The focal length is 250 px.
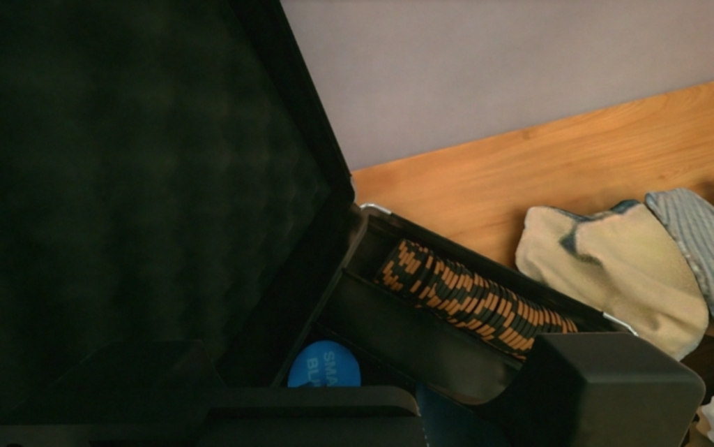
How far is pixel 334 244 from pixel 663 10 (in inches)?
12.28

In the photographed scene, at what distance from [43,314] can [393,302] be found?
17.8cm

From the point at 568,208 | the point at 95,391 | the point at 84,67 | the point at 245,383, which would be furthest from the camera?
the point at 568,208

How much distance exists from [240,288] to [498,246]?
0.211 metres

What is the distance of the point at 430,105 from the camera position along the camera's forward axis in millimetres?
214

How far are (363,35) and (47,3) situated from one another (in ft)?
0.422

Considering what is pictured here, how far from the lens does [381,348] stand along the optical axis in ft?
0.609

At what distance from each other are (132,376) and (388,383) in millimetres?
166

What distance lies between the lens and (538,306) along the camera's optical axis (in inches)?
6.56

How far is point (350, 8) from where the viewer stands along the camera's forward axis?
0.133 m

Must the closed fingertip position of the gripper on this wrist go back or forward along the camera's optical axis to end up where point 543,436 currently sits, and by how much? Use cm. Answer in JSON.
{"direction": "back", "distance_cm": 9.3}

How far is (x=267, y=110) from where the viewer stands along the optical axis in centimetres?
12.6

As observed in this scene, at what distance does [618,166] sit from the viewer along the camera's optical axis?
262 millimetres

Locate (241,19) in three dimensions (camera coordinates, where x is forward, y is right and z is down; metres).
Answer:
(0.109, -0.049, -0.087)

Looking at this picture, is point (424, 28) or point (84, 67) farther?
point (424, 28)

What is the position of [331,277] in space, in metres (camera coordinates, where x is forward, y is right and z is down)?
(0.174, -0.018, 0.037)

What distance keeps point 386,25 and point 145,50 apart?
12.1 centimetres

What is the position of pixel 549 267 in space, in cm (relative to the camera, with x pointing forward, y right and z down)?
(19.7, 15.0, 3.4)

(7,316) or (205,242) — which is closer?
(7,316)

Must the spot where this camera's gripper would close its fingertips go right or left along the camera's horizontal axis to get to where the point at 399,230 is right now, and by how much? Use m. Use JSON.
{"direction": "right", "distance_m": 0.028}

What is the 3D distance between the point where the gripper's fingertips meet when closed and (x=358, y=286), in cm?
7.4

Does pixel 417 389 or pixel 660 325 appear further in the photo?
pixel 660 325

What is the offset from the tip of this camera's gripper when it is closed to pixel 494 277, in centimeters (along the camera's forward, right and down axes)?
(4.0, 9.4, -5.3)

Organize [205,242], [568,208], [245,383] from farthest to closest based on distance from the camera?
[568,208]
[245,383]
[205,242]

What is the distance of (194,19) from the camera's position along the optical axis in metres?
0.093

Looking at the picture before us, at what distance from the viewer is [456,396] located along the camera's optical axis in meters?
0.094

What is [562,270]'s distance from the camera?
0.194 meters
